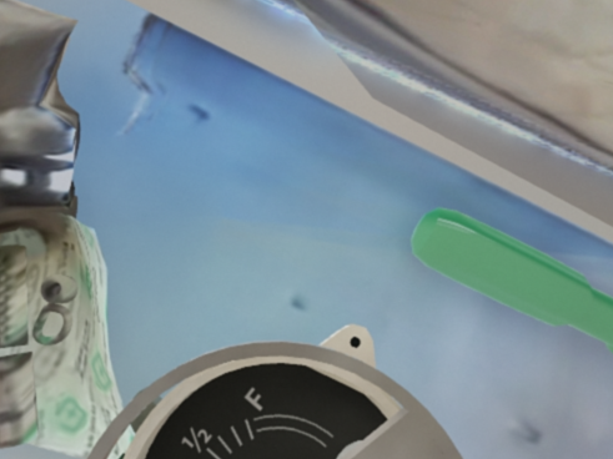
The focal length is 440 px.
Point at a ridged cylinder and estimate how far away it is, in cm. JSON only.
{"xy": [6, 329], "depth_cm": 16.2}
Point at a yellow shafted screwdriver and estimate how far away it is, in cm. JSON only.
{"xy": [546, 293], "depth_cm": 15.2}
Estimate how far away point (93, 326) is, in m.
0.161
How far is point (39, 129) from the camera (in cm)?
14.2
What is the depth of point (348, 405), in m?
0.138
